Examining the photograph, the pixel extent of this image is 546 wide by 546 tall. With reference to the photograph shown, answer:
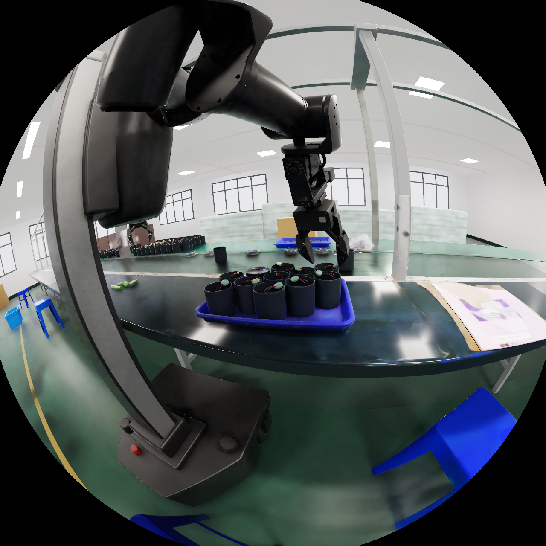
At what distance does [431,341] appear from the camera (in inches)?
10.03

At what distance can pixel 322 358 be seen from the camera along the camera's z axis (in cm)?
27.7

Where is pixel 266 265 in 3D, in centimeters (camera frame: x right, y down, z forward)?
(-2.5, -2.9, 80.7)

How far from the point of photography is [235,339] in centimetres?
34.4

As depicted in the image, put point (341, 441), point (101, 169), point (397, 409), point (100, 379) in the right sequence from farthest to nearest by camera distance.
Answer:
point (100, 379) > point (397, 409) > point (341, 441) > point (101, 169)

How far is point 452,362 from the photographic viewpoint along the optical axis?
202 mm

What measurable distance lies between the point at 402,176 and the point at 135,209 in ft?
2.28

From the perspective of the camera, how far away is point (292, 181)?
322mm

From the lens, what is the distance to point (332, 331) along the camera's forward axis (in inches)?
13.50

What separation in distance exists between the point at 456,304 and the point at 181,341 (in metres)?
0.64

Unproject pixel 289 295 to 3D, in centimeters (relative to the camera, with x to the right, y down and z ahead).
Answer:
(3.3, 4.4, 38.9)

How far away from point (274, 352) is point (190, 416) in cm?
61.6

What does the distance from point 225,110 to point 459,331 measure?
50.9 cm

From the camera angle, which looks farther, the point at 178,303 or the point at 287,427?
the point at 287,427

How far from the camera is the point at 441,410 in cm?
60.4

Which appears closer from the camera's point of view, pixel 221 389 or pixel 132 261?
pixel 221 389

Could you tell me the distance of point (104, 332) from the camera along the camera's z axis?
0.984 feet

